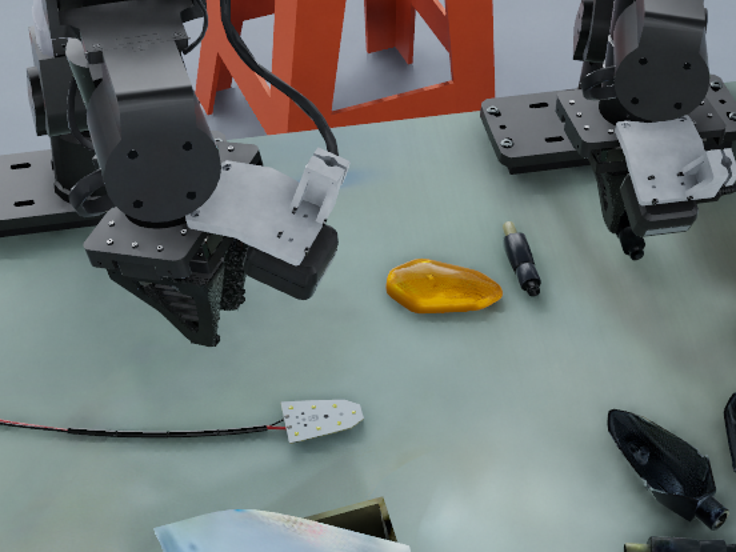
Along the viewing direction, how far away is the lamp housing at <687, 468>? No need to be exact. Reply in plain English. Along the camera's viewing axis, the lamp housing at <687, 468> is 100 centimetres out.
Which is at less depth: pixel <375, 239> or pixel <130, 480>? Reply in plain English. In the depth comparison of pixel <375, 239> and pixel <130, 480>, the closer one is pixel <130, 480>.
depth of pixel <512, 391>
No need to be exact. Reply in plain English. The depth of pixel <512, 391> is 105 centimetres.
